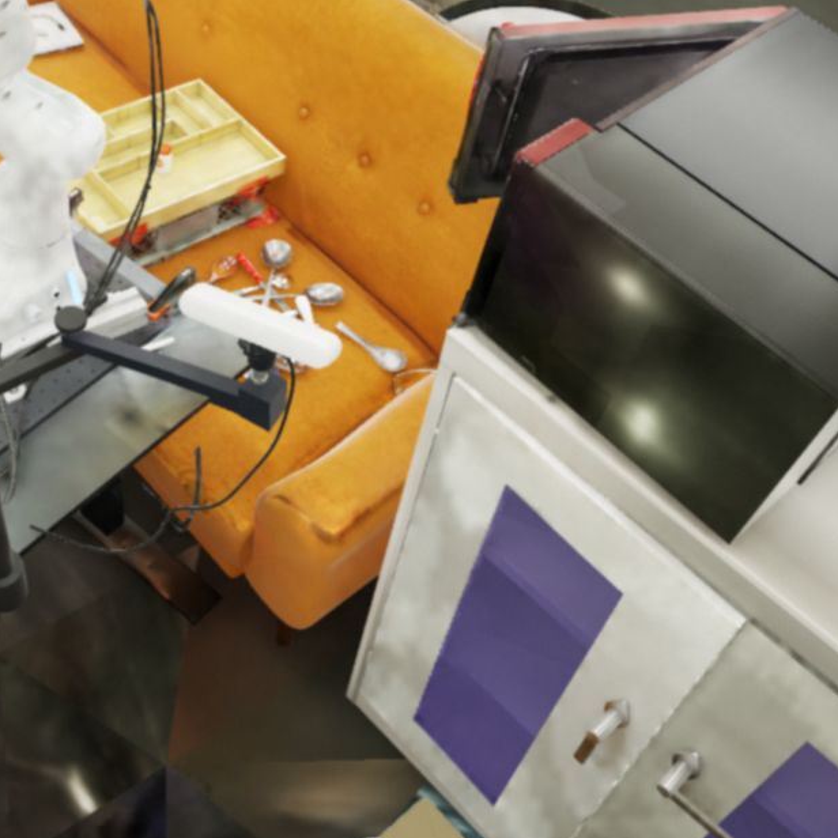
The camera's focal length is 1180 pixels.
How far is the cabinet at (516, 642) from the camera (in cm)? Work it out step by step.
True size ≈ 42.9 cm
Edge pixels: (402, 548), (644, 746)
Size in the image = √((644 − 402)² + (746 − 548)²) = 313 px
Depth = focal length × true size / size in the image = 1180 × 42.9 / 313 = 161.7 cm
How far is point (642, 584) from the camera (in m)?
1.355
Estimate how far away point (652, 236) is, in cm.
115.4
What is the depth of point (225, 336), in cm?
181.9
